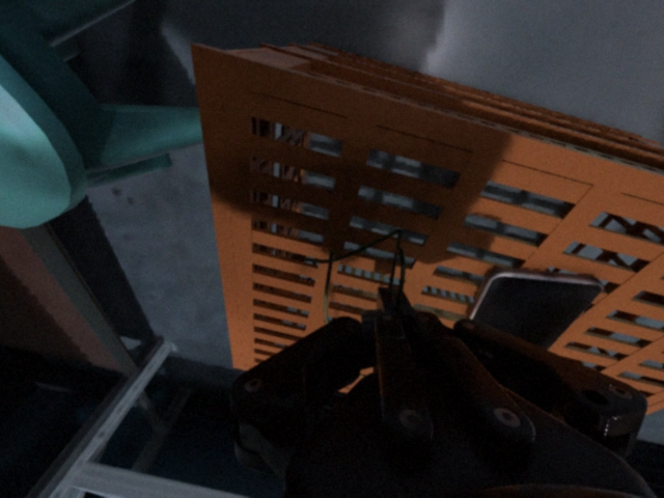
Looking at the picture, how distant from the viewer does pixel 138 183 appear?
53.6 cm

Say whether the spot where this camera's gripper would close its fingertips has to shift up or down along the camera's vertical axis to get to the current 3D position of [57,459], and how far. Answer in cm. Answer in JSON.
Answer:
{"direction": "down", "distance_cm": 46.4}

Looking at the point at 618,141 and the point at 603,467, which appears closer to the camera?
the point at 603,467

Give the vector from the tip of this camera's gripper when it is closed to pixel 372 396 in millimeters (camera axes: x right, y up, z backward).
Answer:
(-25, -11, 87)

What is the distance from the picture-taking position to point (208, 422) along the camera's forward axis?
1186 millimetres

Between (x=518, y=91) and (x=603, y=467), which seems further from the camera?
(x=518, y=91)

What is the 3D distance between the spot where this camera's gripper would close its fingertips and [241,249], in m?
0.12

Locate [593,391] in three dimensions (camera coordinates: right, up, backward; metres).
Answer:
(0.080, -0.043, -0.076)

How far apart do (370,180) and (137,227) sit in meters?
0.65

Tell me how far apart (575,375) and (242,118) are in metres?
0.19

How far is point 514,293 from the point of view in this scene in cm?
18.1

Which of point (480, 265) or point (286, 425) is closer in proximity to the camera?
point (286, 425)

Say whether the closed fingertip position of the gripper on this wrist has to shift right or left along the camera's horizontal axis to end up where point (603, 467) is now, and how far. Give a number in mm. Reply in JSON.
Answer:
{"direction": "right", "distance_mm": 26}

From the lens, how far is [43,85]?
219 mm

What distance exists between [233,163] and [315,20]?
28.9cm

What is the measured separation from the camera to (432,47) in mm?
324

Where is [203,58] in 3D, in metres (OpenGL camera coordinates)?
(-0.063, 0.095, -0.134)

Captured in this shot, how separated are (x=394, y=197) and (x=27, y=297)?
86.3 centimetres

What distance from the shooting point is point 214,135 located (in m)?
0.16

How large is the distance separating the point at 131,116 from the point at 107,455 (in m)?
1.40

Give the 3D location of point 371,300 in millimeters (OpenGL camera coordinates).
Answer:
(36, -44, -227)

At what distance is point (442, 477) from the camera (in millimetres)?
57

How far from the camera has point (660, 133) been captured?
333 millimetres

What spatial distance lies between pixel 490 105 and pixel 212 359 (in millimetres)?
1076

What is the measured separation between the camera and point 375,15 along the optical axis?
0.32 meters

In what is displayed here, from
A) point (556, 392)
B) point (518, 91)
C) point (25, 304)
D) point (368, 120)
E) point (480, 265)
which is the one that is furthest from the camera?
point (25, 304)

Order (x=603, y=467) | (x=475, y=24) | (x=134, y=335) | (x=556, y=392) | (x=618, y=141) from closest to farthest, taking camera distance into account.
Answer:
(x=603, y=467) < (x=556, y=392) < (x=618, y=141) < (x=475, y=24) < (x=134, y=335)
